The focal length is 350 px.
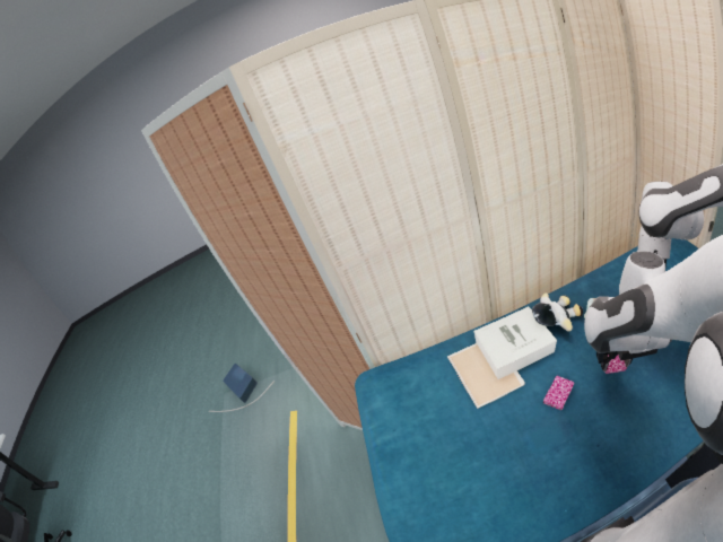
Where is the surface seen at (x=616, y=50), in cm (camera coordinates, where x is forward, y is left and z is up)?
(83.9, -93.8, 81.3)

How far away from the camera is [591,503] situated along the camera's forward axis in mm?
535

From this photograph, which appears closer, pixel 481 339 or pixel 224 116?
pixel 224 116

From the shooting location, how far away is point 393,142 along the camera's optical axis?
2.559 feet

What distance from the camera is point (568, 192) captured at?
1.014m

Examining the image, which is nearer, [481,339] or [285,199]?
[285,199]

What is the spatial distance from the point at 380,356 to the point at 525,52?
1.024 m

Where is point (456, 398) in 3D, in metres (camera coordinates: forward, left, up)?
(0.908, -0.270, -0.360)

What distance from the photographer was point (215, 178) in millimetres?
847

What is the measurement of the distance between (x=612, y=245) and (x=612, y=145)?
0.511 meters

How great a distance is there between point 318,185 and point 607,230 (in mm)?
1253

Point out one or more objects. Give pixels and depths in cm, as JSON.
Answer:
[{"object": "peach notebook", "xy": [468, 373], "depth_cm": 95.2}, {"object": "white box", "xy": [530, 343], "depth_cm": 88.1}]

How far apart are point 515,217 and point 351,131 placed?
23.26 inches

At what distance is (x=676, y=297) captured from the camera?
0.271 m

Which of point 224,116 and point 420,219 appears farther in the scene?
point 420,219

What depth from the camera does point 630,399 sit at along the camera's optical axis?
671mm

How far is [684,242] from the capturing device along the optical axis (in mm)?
932

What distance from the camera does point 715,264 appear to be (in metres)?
0.195
